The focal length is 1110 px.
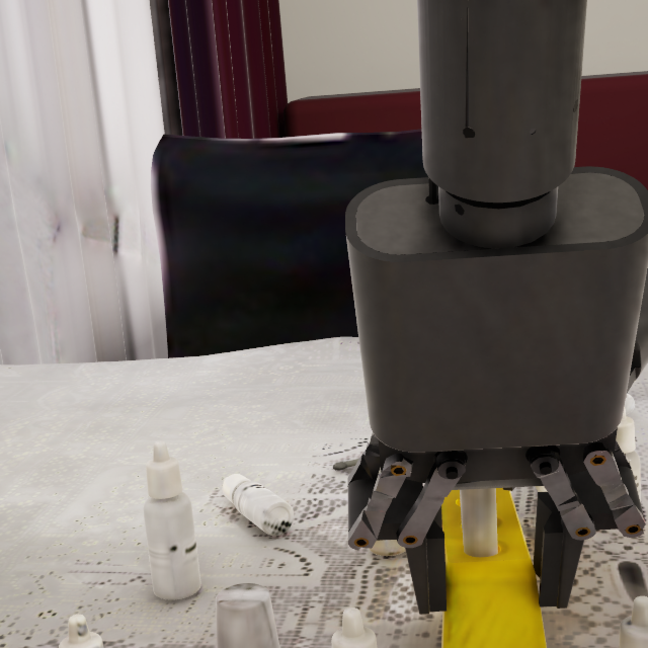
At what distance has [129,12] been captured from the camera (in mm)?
2191

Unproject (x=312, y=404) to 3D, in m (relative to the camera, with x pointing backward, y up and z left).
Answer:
(-0.901, -0.065, 0.009)

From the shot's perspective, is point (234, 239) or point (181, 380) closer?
point (181, 380)

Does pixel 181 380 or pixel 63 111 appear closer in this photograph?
pixel 181 380

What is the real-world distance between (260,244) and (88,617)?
64.2 centimetres

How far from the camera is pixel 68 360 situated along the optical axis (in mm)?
1831

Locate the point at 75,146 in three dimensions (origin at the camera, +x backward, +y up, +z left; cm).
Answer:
(-190.9, 30.5, 42.7)

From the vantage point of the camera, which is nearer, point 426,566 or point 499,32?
point 499,32

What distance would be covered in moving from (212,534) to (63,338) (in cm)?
120.5

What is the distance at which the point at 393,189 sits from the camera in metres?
0.372

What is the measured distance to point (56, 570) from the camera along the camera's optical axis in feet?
2.099

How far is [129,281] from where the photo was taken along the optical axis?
2114 millimetres

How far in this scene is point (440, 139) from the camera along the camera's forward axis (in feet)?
1.059

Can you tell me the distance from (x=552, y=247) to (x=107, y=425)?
60.9 cm

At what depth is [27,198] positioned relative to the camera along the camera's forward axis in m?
1.724

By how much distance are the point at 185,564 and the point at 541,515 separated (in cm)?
20.6

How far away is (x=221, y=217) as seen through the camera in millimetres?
1181
